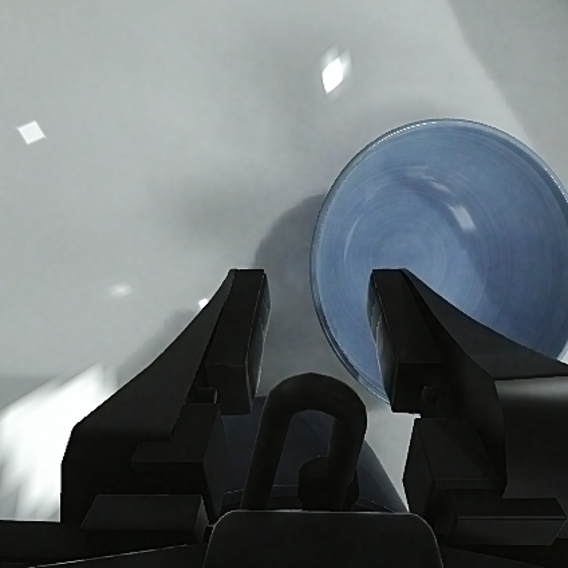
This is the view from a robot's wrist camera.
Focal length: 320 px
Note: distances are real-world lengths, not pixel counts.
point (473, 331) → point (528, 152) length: 4.5 inches
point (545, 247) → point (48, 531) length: 8.1 inches
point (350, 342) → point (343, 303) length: 0.9 inches
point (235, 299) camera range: 4.1 inches
